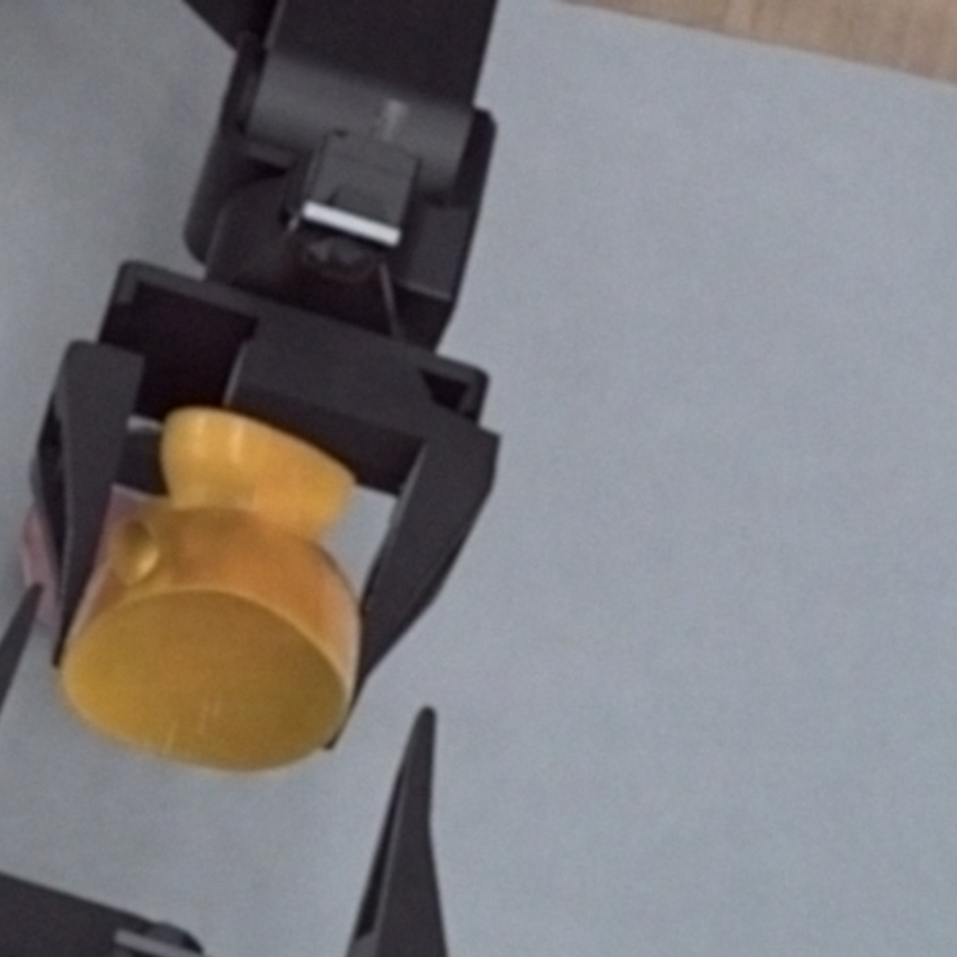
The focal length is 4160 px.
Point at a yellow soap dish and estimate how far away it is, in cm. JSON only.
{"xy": [199, 611], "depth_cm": 109.0}
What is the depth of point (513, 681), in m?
1.264
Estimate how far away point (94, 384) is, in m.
1.062
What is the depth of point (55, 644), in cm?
106.0
